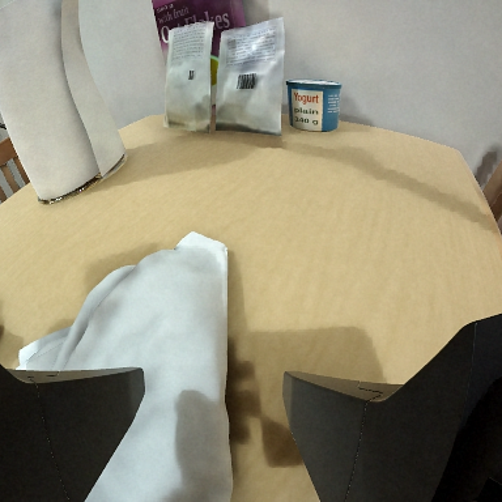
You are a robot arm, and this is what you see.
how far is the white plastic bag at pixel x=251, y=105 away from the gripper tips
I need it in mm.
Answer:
377 mm
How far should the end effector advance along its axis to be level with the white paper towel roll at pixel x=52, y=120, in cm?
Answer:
11.9 cm
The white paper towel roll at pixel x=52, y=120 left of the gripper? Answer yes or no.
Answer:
yes
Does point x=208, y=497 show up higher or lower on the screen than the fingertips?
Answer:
lower
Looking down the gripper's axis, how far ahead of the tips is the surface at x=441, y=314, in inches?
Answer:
1.4 in
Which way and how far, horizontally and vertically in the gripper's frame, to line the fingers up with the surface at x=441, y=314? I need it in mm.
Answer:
135 mm to the right, 15 mm up
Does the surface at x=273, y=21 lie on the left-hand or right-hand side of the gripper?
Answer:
right
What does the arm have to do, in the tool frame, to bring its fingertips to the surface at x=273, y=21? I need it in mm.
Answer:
66 mm to the right, 407 mm up, 127 mm forward
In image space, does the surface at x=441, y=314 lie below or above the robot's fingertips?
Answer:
above
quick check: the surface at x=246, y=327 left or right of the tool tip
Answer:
right
